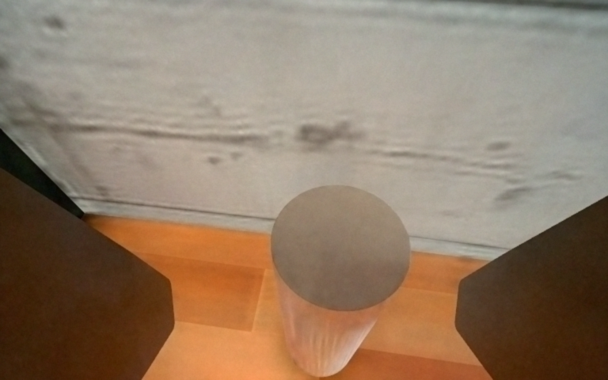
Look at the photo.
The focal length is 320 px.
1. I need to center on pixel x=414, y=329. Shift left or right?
Right.
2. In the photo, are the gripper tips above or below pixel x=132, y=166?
Below.
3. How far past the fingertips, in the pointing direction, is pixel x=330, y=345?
8 mm.
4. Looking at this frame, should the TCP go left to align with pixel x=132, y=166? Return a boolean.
True
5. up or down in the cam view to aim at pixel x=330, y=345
Down.
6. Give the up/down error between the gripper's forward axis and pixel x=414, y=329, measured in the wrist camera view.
Down: 52 mm.
